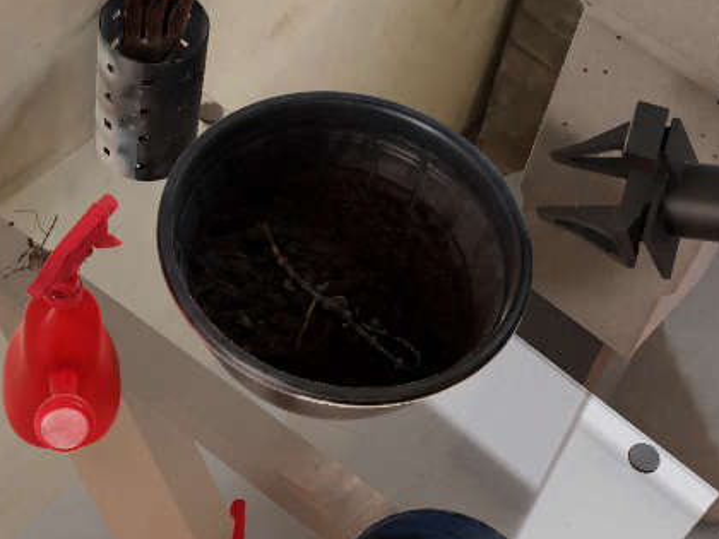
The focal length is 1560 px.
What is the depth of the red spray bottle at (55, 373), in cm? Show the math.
Actual span ~ 10.2 cm
Edge pixels: (1, 386), (117, 359)
Span in pixels = sqrt((117 - 1)**2 + (386 - 359)**2) = 119 px
Distance from the camera = focal length * actual span / span in pixels = 1560 * 10.2 / 119 = 133.7 cm
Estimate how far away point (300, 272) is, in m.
1.42
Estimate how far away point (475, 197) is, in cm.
140.5
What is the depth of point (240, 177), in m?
1.45
